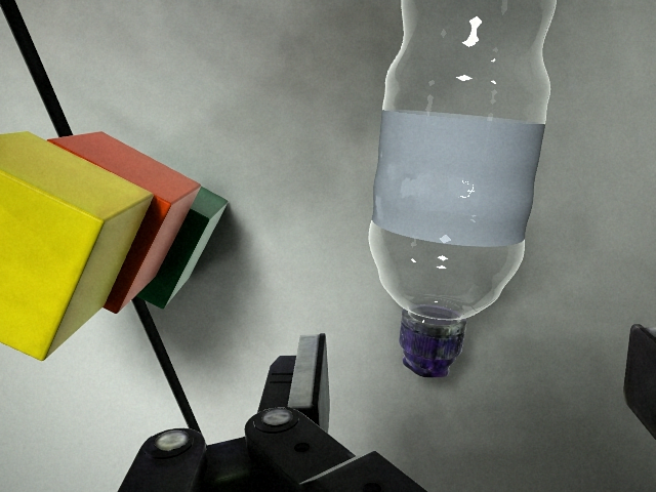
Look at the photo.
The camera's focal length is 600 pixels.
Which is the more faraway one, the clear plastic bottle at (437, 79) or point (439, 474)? Point (439, 474).
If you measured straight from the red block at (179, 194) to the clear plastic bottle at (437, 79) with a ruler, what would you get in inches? 4.4 inches.
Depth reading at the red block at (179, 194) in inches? 9.2 inches.
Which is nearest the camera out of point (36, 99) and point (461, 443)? Point (36, 99).
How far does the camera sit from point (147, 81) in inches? 12.0 inches.
